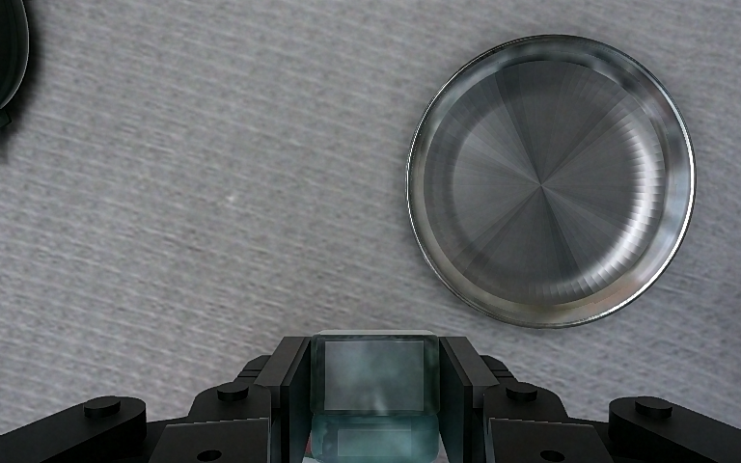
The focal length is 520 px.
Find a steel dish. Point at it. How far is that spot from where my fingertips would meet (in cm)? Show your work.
Where the fingertips would meet: at (375, 385), depth: about 12.3 cm
Steel dish: at (576, 233), depth: about 25.8 cm
Ahead = object depth - fingertip depth = 25.8 - 12.3 = 13.5 cm
Right of the fingertips: about 10.1 cm
Down from the fingertips: about -3.5 cm
Straight-line distance = sqrt(ahead^2 + right^2 + down^2) = sqrt(13.5^2 + 10.1^2 + (-3.5)^2) = 17.2 cm
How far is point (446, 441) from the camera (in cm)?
11.2
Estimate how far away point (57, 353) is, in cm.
25.8
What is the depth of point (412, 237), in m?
0.258
